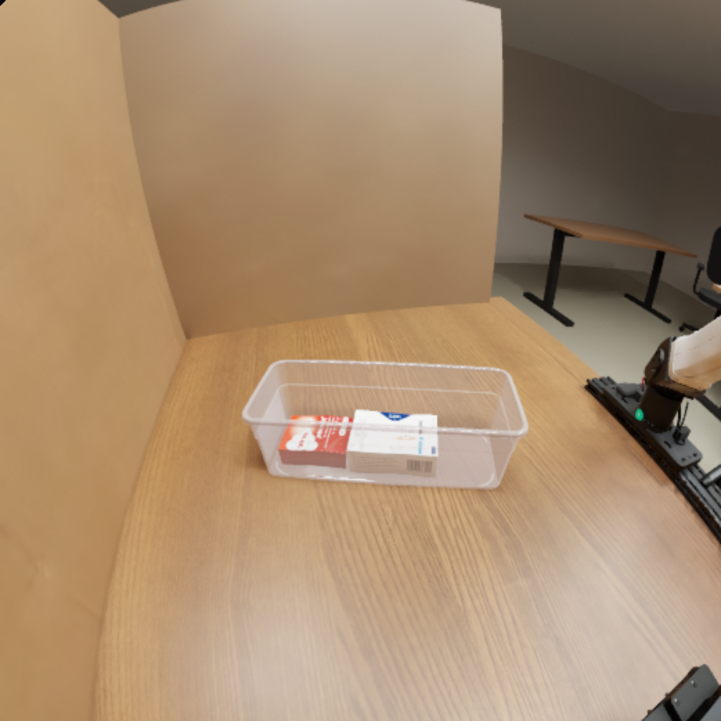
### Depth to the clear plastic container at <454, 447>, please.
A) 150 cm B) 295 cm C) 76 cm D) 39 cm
D) 39 cm

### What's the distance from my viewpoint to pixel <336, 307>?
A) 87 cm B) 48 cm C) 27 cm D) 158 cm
A) 87 cm

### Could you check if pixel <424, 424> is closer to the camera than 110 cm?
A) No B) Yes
B) Yes

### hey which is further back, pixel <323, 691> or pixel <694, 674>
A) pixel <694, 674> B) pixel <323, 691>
B) pixel <323, 691>

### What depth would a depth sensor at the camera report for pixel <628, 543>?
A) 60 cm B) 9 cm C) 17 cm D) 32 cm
D) 32 cm

